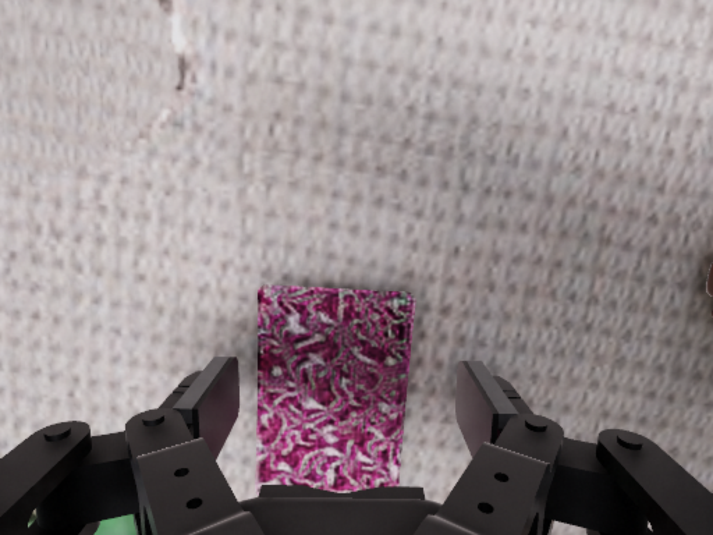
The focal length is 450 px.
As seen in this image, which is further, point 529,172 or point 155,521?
point 529,172

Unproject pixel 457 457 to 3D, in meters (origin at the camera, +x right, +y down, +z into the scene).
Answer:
(0.040, 0.076, 0.178)

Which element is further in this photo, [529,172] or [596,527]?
[529,172]

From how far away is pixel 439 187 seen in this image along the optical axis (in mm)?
158

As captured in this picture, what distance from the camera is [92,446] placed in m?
0.102

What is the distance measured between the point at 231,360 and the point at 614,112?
0.501 feet

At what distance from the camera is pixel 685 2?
0.146 m

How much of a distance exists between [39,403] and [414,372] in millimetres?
146

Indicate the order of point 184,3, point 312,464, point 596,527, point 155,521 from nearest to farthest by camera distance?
point 155,521, point 596,527, point 184,3, point 312,464

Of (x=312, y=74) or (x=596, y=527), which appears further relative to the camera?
(x=312, y=74)

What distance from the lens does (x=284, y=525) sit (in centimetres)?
7.4

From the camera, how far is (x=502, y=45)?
5.84 inches

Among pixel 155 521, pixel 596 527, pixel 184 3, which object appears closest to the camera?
pixel 155 521

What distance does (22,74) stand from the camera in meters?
0.150

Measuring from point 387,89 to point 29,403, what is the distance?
7.08 inches

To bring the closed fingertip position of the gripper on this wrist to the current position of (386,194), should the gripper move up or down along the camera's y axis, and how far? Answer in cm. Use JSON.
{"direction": "up", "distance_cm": 6.5}

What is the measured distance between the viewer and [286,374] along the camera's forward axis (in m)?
0.168

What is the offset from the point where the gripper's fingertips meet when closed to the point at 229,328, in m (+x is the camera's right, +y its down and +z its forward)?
(-0.045, -0.016, 0.016)

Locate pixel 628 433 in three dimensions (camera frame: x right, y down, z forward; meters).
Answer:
(0.060, 0.037, 0.099)

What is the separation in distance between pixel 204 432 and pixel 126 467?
0.83 inches

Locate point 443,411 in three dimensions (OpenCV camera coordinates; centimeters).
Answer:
(3.4, 5.6, 17.4)

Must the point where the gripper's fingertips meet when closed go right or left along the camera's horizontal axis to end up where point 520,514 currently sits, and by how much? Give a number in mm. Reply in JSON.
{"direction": "right", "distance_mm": 28}

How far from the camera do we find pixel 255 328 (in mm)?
168

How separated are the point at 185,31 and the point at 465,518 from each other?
15.9 cm

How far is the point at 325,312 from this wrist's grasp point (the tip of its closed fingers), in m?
0.026

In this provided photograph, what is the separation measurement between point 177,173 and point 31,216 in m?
0.056

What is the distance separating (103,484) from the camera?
9.7cm
